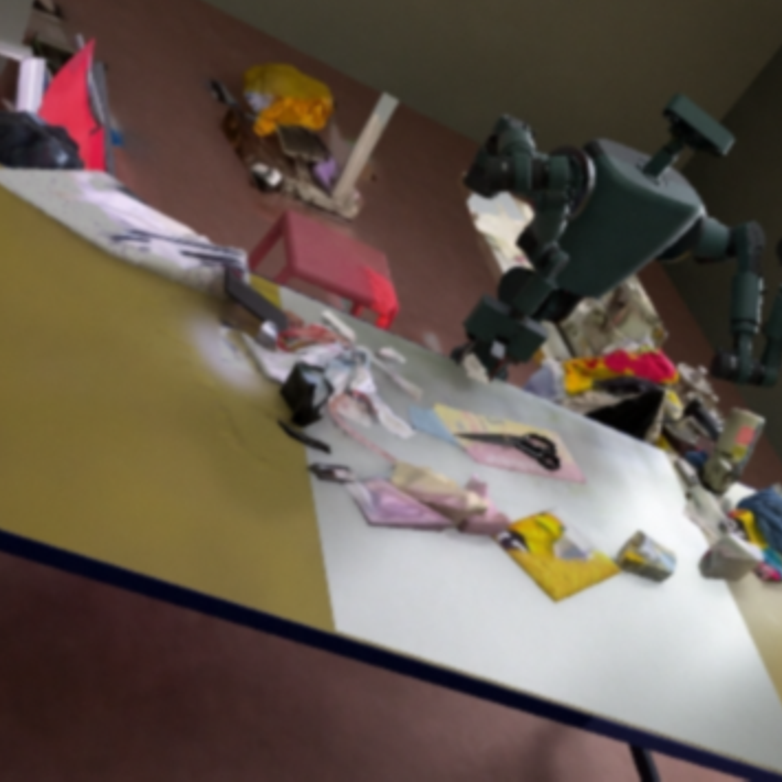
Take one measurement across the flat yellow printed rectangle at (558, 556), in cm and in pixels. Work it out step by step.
Actual size ≈ 16.9 cm
Endpoints: (522, 519), (590, 588)
Size in the image = √((590 − 522)² + (588 − 519)²) = 97 px
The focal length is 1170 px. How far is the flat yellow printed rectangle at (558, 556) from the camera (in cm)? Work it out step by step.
Depth = focal length × actual size / size in the image = 1170 × 16.9 / 97 = 203.8 cm
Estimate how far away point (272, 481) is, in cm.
185.8
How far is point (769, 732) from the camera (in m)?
2.061
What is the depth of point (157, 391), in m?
1.880
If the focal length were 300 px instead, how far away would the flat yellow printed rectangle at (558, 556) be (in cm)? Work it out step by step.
Depth = focal length × actual size / size in the image = 300 × 16.9 / 97 = 52.3 cm
